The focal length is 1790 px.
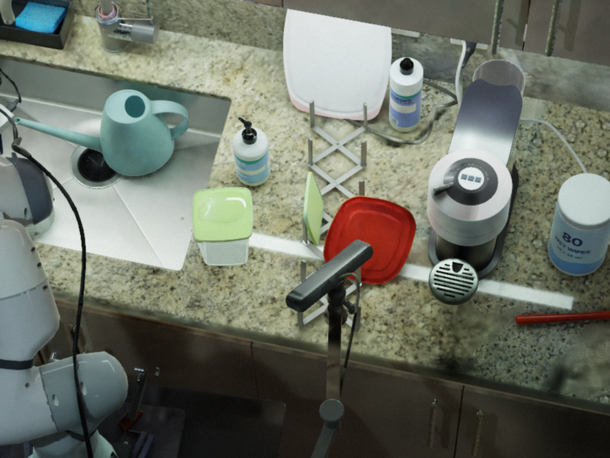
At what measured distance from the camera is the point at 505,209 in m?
3.050

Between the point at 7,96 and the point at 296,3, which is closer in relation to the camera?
the point at 296,3

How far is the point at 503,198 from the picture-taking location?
3039 mm

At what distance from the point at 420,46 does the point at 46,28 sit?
74.0cm

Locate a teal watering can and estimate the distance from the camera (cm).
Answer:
(149, 144), 351.9 cm

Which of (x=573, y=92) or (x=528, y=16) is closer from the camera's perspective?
(x=528, y=16)

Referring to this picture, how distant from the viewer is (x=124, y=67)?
353.7 centimetres

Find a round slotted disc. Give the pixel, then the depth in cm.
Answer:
[445,277], 323.5 cm

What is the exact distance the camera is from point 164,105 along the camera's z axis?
11.483 feet

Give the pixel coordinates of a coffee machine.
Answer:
[490,133]

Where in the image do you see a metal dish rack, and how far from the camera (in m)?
(331,186), 3.385 m

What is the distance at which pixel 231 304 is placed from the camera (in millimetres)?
3290

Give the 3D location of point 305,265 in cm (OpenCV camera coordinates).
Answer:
(0.0, 6.5, 322.2)

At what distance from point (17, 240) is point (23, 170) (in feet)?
0.442

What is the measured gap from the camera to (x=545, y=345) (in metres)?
3.235

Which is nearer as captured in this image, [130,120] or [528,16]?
[528,16]

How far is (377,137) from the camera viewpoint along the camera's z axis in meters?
3.446

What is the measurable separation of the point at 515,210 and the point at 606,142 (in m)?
0.231

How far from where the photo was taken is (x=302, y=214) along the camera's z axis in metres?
3.373

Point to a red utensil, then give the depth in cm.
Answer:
[519,320], 324.1 cm

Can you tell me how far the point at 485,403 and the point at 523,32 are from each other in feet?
2.802

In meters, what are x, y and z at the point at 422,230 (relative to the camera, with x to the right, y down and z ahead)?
(0.221, 0.002, 3.350)
